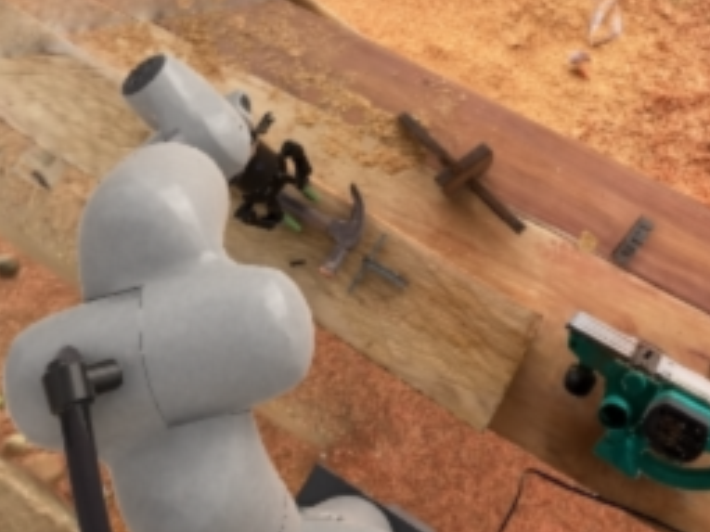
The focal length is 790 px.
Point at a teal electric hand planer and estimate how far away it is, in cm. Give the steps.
Pixel: (630, 408)
Edges: (633, 479), (695, 373)
Size in the image = sqrt((695 - 633)^2 + (479 - 373)^2) = 123 px
Actual size: about 16.9 cm
Distance = focal length * actual size / size in the image = 790 * 16.9 / 123 = 108.5 cm
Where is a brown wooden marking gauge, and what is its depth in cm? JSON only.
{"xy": [480, 157], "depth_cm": 124.2}
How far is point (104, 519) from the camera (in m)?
0.513
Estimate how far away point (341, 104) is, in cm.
135.7
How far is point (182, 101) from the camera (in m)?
0.918
